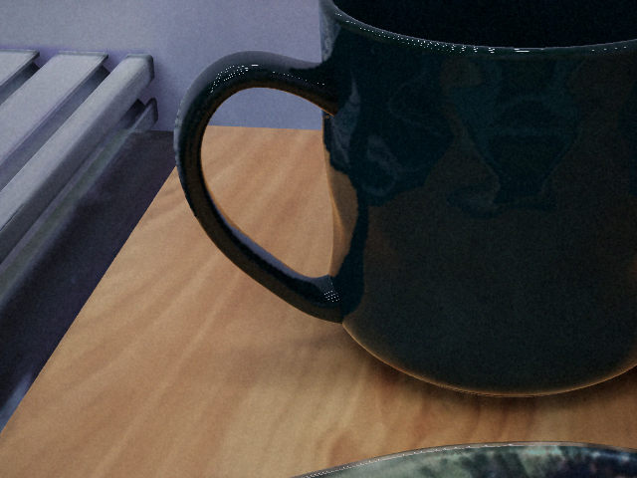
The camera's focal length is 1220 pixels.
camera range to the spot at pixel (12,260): 0.387 m
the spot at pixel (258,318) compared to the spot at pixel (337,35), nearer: the spot at pixel (337,35)
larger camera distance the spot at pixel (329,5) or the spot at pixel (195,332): the spot at pixel (195,332)
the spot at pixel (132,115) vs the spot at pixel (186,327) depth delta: 0.187 m
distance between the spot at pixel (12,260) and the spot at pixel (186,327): 0.100 m
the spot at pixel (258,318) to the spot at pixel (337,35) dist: 0.088 m
